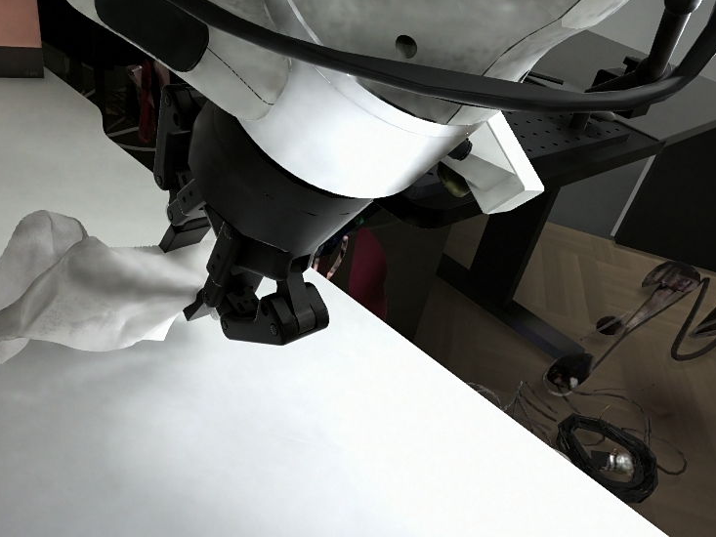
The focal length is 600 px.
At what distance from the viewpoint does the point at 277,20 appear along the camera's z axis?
0.161 metres

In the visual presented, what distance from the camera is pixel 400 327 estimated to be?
4.913 feet

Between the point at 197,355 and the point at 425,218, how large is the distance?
0.231 meters

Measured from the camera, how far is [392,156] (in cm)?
18.1

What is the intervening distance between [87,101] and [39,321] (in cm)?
57.5

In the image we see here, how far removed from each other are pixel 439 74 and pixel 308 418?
31.4 cm

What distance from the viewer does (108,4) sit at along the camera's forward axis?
0.550 feet

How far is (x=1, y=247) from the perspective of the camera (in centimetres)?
48.8

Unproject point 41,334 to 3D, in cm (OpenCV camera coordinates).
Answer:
(-13.2, 2.8, 25.6)

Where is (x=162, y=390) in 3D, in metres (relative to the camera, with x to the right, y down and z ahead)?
(-0.129, 0.080, 0.401)

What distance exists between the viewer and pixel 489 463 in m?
0.401

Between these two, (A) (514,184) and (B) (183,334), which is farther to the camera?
(B) (183,334)

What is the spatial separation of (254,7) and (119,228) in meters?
0.422

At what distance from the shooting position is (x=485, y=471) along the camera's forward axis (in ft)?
1.296

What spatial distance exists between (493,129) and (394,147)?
0.092 meters

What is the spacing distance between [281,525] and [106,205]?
14.23 inches

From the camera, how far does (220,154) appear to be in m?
0.216

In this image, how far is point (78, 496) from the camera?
330 mm

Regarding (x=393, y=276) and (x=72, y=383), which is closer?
(x=72, y=383)

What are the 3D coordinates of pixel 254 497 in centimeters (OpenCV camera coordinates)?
(-6.0, 13.3, 34.8)

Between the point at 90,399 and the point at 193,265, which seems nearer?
the point at 193,265

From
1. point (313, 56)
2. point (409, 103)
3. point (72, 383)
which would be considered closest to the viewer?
point (313, 56)

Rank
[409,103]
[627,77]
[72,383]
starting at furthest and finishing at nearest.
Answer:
1. [627,77]
2. [72,383]
3. [409,103]
